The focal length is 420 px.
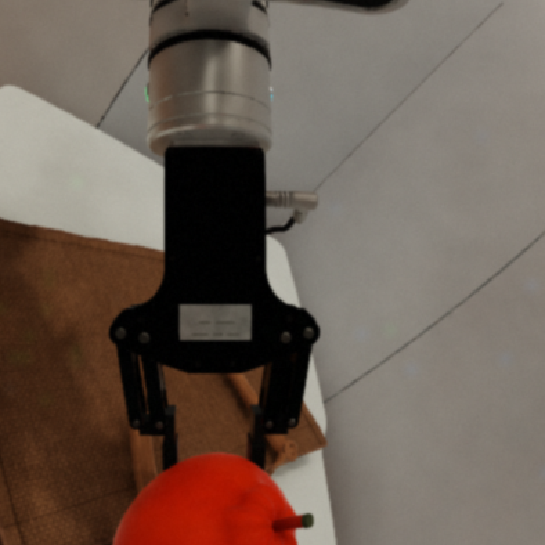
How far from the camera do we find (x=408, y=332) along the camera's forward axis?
508 millimetres

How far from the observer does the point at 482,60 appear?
634 millimetres

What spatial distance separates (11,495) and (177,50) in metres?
0.247

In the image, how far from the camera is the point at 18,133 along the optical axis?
47.9cm

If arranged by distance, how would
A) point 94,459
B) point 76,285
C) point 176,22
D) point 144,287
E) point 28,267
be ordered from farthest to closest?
point 144,287
point 76,285
point 28,267
point 94,459
point 176,22

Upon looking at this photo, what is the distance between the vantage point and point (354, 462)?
0.462m

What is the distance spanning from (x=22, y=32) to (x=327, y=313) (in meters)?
0.697

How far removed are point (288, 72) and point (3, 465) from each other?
69.7 cm

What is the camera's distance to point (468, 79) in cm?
64.3

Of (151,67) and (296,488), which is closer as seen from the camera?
(151,67)

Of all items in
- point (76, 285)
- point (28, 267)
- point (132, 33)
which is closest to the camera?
point (28, 267)

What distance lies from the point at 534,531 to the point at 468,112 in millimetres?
585

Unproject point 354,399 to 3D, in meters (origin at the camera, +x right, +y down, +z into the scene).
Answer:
(0.109, 0.158, 0.518)

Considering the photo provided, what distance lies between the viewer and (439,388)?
17.08 inches

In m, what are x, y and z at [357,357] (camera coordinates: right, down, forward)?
(0.116, 0.111, 0.553)

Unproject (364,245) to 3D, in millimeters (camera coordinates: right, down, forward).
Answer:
(146, -45, 662)

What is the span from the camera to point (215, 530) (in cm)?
12.8

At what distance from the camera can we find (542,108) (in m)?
0.487

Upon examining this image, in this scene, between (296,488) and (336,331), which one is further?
(336,331)

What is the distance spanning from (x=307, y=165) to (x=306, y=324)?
689 mm

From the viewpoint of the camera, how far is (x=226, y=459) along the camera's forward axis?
165 mm

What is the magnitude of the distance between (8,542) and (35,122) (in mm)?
563

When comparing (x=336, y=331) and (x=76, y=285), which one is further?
(x=336, y=331)
